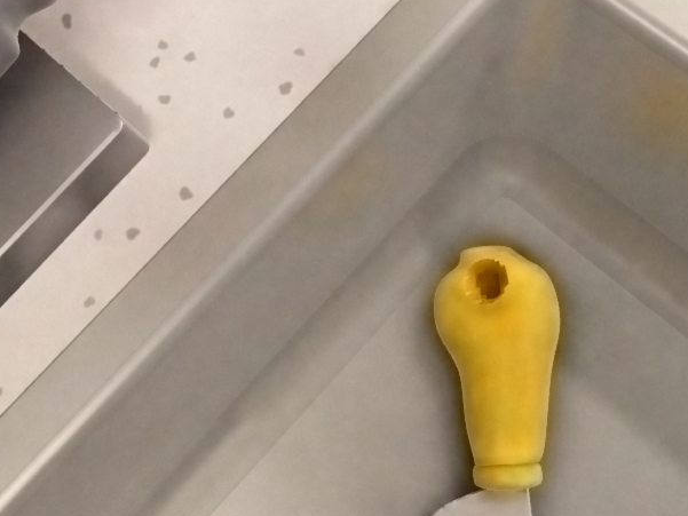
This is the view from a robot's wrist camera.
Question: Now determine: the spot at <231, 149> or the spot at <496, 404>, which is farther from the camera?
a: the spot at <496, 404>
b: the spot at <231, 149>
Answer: a

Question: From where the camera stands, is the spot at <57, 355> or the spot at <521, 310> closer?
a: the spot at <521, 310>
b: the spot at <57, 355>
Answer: b

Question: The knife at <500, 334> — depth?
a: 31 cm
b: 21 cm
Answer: b

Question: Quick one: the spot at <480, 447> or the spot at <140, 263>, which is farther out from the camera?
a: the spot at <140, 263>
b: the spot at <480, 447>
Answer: b

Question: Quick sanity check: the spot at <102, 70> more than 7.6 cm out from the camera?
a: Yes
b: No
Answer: a

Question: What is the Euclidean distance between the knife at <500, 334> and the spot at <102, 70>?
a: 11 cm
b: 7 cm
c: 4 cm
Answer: a

